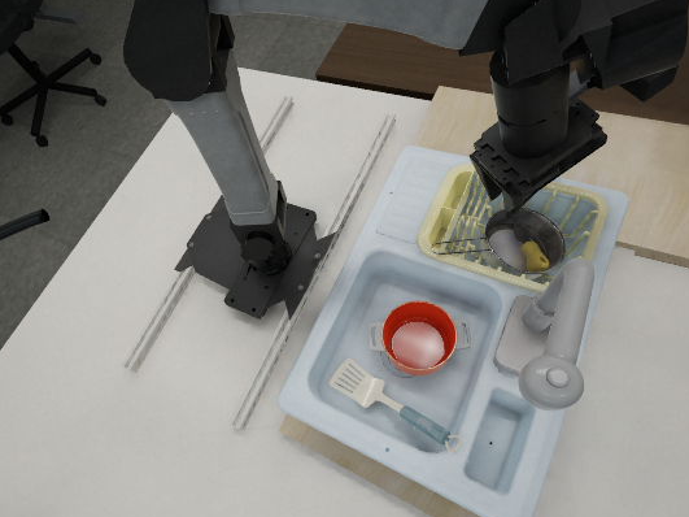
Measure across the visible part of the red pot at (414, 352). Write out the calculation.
Real span ≈ 9.0 cm
Edge pixels: (399, 305), (440, 368)
Apparent span = √((440 - 399)² + (368 - 305)²) = 75 px
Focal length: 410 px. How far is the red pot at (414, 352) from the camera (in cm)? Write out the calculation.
Depth = focal length · real span / apparent span = 410 · 9.0 / 75 = 49.2 cm
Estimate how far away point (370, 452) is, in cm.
44.6
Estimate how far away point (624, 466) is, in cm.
47.0
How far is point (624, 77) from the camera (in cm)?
31.3
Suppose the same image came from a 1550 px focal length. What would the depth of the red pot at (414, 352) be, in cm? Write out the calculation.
Depth = focal length · real span / apparent span = 1550 · 9.0 / 75 = 186.0 cm
